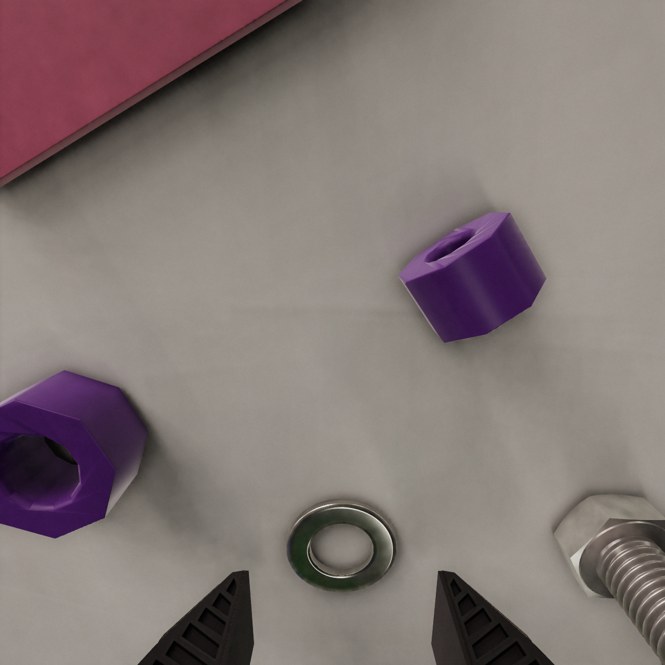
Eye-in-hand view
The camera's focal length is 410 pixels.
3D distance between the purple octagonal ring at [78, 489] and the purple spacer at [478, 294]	11.2 cm
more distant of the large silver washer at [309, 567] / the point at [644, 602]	the large silver washer at [309, 567]
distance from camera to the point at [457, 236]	10.1 cm
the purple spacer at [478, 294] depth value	8.6 cm
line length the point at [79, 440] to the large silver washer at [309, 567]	8.3 cm
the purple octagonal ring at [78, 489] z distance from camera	10.9 cm
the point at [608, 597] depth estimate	13.0 cm
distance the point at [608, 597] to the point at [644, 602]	2.7 cm
